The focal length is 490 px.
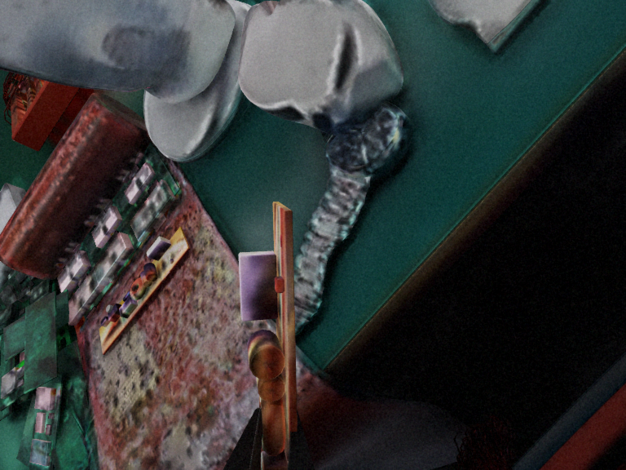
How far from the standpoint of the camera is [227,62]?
0.331 m

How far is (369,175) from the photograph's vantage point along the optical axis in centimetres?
24.8

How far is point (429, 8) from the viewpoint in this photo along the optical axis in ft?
0.873

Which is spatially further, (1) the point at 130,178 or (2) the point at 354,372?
(2) the point at 354,372

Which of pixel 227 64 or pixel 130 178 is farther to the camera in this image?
pixel 130 178

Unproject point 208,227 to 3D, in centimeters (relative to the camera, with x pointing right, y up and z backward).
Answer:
(-6.8, 0.5, -31.4)

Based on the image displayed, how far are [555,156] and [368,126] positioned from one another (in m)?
0.090

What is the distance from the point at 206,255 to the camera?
306 mm

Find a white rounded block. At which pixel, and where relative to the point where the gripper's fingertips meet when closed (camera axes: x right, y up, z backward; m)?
[347,81], offset (0.025, 0.114, -0.115)

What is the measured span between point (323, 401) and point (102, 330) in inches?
7.52

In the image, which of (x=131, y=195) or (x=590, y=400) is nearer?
(x=590, y=400)

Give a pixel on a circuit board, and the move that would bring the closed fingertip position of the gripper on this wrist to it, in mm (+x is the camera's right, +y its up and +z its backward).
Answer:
(275,275), offset (-1, 31, 0)

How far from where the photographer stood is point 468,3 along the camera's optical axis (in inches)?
9.30

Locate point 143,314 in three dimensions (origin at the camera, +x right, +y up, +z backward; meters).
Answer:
(-0.115, -0.054, -0.331)

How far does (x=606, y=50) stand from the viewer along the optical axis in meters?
0.204

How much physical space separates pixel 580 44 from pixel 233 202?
0.209m

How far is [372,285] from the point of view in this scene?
240mm

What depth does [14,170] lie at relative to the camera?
0.561m

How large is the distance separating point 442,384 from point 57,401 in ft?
2.584
